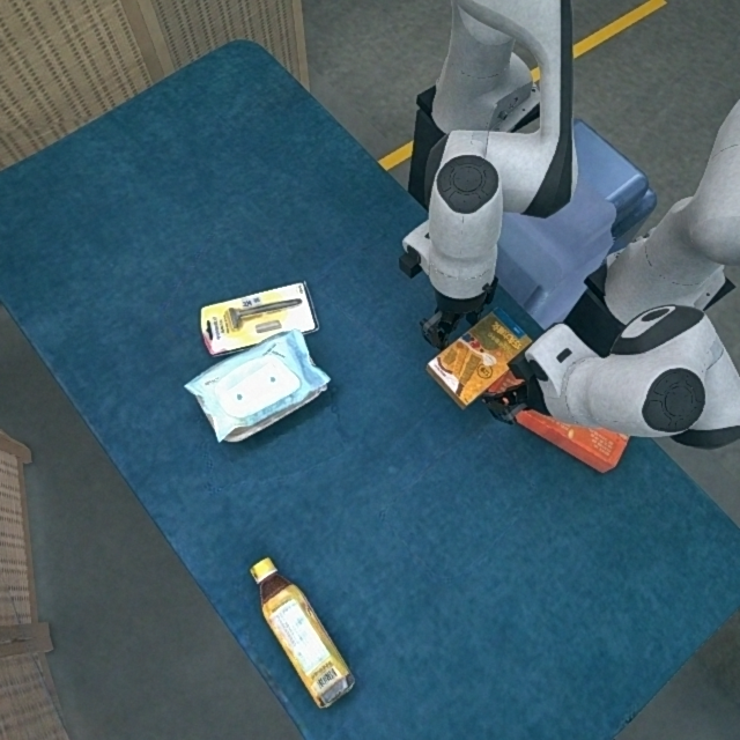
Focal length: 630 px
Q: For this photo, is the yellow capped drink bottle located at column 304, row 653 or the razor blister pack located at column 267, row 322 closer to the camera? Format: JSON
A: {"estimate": "yellow capped drink bottle"}
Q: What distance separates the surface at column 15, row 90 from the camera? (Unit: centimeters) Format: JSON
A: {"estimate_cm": 145.3}
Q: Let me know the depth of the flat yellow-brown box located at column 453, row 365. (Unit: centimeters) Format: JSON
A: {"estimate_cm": 96.3}
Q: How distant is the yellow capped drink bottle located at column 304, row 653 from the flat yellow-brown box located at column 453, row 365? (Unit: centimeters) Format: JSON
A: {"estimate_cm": 46.2}
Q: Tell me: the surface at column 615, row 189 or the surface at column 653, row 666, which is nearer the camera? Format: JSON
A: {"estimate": "surface at column 653, row 666"}
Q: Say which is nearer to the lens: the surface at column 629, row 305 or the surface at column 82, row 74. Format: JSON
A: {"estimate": "surface at column 629, row 305"}
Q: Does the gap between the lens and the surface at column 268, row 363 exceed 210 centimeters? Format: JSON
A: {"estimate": false}
